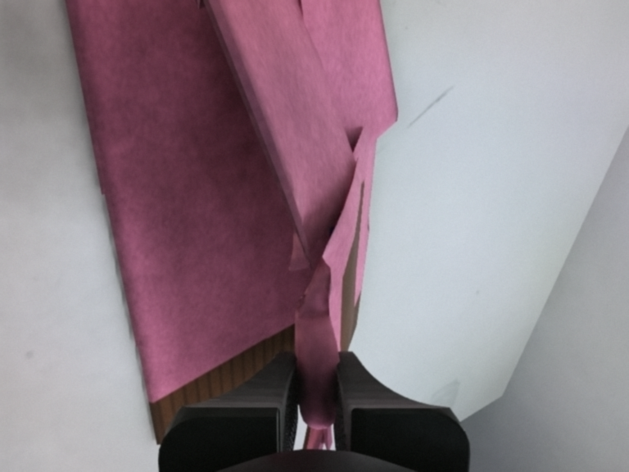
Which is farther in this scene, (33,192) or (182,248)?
(182,248)

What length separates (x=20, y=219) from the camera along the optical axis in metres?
0.194

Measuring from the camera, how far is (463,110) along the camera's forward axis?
35.3 cm

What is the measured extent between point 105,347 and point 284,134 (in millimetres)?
135

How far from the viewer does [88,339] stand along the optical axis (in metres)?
0.236

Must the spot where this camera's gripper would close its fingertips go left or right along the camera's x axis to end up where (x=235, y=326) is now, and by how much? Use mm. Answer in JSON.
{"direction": "left", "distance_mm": 40}

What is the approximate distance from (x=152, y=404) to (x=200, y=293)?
6.0cm

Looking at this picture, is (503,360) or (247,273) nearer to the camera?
(247,273)

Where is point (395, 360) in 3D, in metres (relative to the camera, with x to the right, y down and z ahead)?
(0.063, 0.097, 0.448)

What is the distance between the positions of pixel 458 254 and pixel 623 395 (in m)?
0.317

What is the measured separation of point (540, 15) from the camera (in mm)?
365

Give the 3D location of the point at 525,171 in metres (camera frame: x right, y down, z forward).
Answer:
(0.167, -0.051, 0.455)

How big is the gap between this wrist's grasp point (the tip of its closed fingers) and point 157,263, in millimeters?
87

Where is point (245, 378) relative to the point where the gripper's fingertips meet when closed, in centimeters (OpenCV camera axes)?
(-3.8, 2.9, 12.3)

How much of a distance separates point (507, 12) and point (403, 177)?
0.114 m

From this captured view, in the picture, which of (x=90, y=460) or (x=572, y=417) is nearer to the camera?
(x=90, y=460)

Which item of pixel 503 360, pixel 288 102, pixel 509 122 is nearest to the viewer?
pixel 288 102

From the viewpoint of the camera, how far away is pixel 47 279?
8.32 inches

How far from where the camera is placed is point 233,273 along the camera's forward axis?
270 millimetres

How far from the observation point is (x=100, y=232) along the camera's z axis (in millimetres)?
217

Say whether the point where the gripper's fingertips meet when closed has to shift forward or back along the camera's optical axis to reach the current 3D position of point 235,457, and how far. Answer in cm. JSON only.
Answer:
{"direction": "back", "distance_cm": 7.4}

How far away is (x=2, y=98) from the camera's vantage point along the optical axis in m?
0.174

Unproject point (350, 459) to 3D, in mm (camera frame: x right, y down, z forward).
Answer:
(6, 38, 99)

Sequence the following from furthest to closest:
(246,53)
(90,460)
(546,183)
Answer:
(546,183)
(90,460)
(246,53)

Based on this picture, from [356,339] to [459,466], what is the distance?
27.0 centimetres

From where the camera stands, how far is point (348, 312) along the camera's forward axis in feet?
0.773

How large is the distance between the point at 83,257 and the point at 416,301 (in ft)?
0.877
